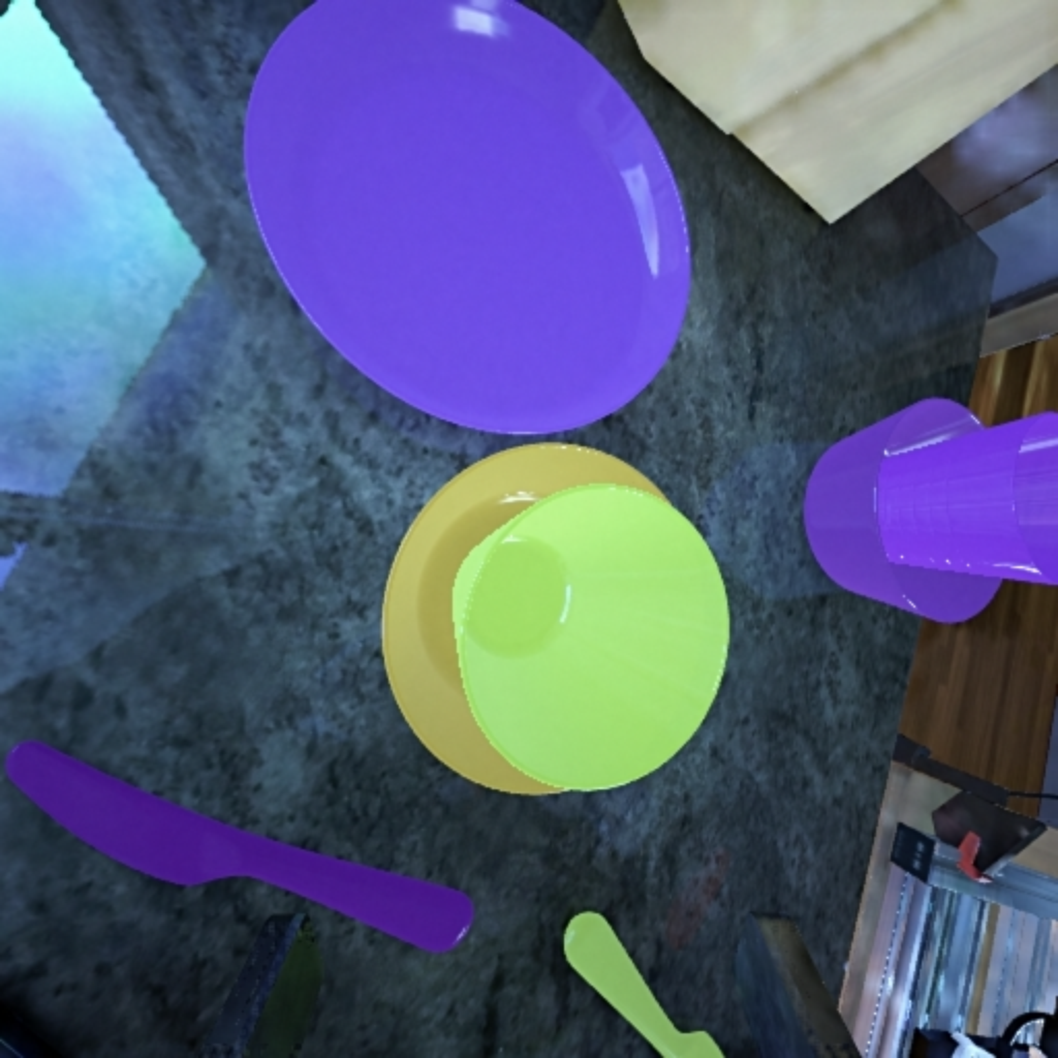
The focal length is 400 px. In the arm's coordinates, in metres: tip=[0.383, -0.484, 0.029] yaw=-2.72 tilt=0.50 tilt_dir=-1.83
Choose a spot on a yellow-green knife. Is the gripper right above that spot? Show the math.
Yellow-green knife: pixel (581, 949)
Going straight down, the gripper lands at: (487, 766)
Gap right in the picture: about 0.052 m
Gap up in the picture: about -0.107 m
Picture right, in the arm's axes = (cos(yaw), sin(yaw)) = (cos(-2.72), sin(-2.72)) = (-0.912, -0.409)
Picture up, in the arm's axes = (-sin(yaw), cos(yaw)) = (0.409, -0.912)
Move = gap right * picture right + gap up * picture up = 0.052 * (-0.912, -0.409) + (-0.107) * (0.409, -0.912) = (-0.091, 0.076) m
Goal = tip + move = (0.383, -0.484) + (-0.091, 0.076) = (0.292, -0.408) m
Length of the move = sqrt((-0.091)^2 + 0.076^2) = 0.119 m
Lined up (within 0.02 m)? 0.119 >= 0.02, so no
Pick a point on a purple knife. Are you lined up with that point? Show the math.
Purple knife: pixel (428, 916)
Going straight down, the gripper lands at: (487, 766)
Gap right in the picture: about -0.016 m
Gap up in the picture: about -0.074 m
Picture right, in the arm's axes = (cos(yaw), sin(yaw)) = (cos(-2.72), sin(-2.72)) = (-0.912, -0.409)
Picture up, in the arm's axes = (-sin(yaw), cos(yaw)) = (0.409, -0.912)
Move = gap right * picture right + gap up * picture up = -0.016 * (-0.912, -0.409) + (-0.074) * (0.409, -0.912) = (-0.016, 0.074) m
Goal = tip + move = (0.383, -0.484) + (-0.016, 0.074) = (0.367, -0.410) m
Length of the move = sqrt((-0.016)^2 + 0.074^2) = 0.076 m
Lined up (within 0.02 m)? 0.076 >= 0.02, so no
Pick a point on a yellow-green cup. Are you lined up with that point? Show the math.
Yellow-green cup: pixel (623, 577)
Going straight down, the gripper lands at: (487, 766)
Gap right in the picture: about 0.052 m
Gap up in the picture: about 0.061 m
Picture right, in the arm's axes = (cos(yaw), sin(yaw)) = (cos(-2.72), sin(-2.72)) = (-0.912, -0.409)
Picture up, in the arm's axes = (-sin(yaw), cos(yaw)) = (0.409, -0.912)
Move = gap right * picture right + gap up * picture up = 0.052 * (-0.912, -0.409) + 0.061 * (0.409, -0.912) = (-0.022, -0.077) m
Goal = tip + move = (0.383, -0.484) + (-0.022, -0.077) = (0.361, -0.561) m
Length of the move = sqrt((-0.022)^2 + (-0.077)^2) = 0.080 m
Lined up (within 0.02 m)? 0.080 >= 0.02, so no
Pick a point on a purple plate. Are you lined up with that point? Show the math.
Purple plate: pixel (420, 195)
Going straight down, the gripper lands at: (487, 766)
Gap right in the picture: about -0.021 m
Gap up in the picture: about 0.226 m
Picture right, in the arm's axes = (cos(yaw), sin(yaw)) = (cos(-2.72), sin(-2.72)) = (-0.912, -0.409)
Picture up, in the arm's axes = (-sin(yaw), cos(yaw)) = (0.409, -0.912)
Move = gap right * picture right + gap up * picture up = -0.021 * (-0.912, -0.409) + 0.226 * (0.409, -0.912) = (0.112, -0.198) m
Goal = tip + move = (0.383, -0.484) + (0.112, -0.198) = (0.495, -0.682) m
Length of the move = sqrt(0.112^2 + (-0.198)^2) = 0.227 m
Lined up (within 0.02 m)? 0.227 >= 0.02, so no
